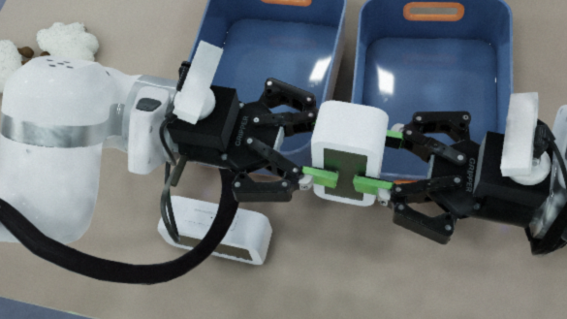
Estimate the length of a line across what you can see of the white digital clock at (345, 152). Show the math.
Real size ~ 6.8 cm
Edge pixels: (311, 147), (382, 158)
Size in pixels = sqrt((382 - 311)**2 + (158 - 147)**2) = 72 px
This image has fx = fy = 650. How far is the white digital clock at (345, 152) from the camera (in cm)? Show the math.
Distance = focal length * real size / size in pixels = 650 * 6.8 / 72 = 61.4 cm
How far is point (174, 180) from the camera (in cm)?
67.0
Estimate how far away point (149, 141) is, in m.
0.629
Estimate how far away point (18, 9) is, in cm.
111.9
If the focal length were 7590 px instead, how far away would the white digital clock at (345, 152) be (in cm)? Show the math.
Distance = focal length * real size / size in pixels = 7590 * 6.8 / 72 = 716.8 cm
